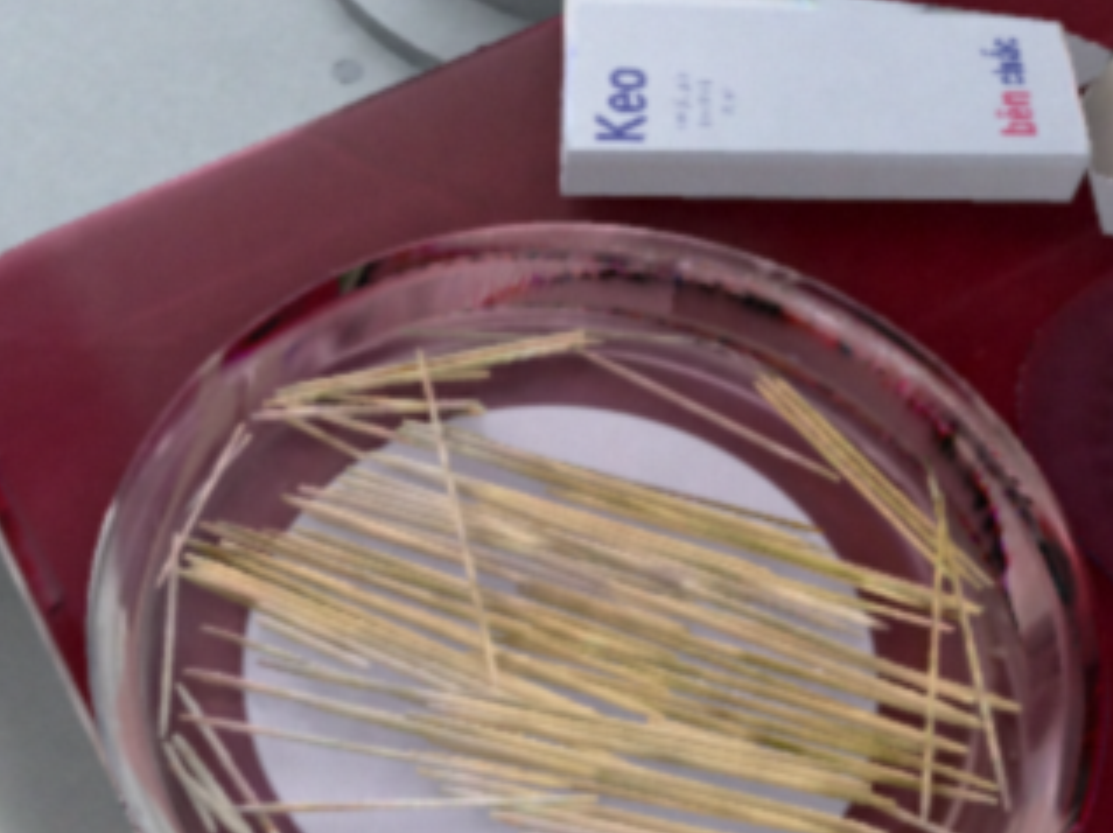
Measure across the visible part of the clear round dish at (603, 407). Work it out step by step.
True span ≈ 15.6 cm
Edges: (87, 668), (1108, 668)
Apparent span = 1108 − 87 = 1021 px
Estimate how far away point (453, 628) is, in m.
0.255
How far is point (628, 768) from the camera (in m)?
0.239
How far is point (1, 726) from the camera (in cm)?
58.7
